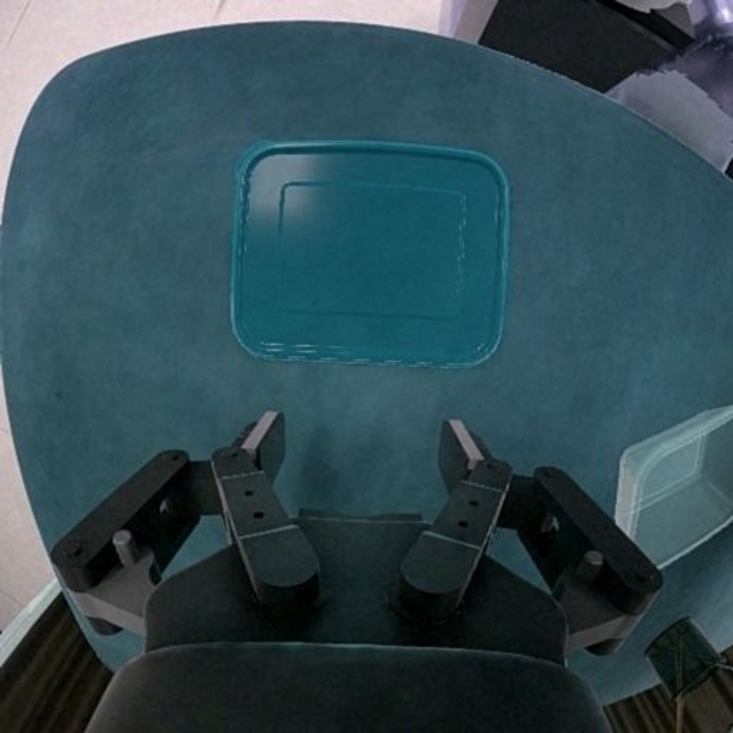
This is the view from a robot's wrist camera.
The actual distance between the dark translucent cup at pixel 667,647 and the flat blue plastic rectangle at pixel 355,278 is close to 22.2 inches.
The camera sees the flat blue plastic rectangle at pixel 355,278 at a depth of 6.8 inches.
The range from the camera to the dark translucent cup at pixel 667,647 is 9.7 inches.
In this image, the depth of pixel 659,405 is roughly 7.7 inches.
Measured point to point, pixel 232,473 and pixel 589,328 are 7.8 inches apart.
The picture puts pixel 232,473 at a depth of 3.8 inches.
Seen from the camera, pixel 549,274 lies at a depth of 7.0 inches.
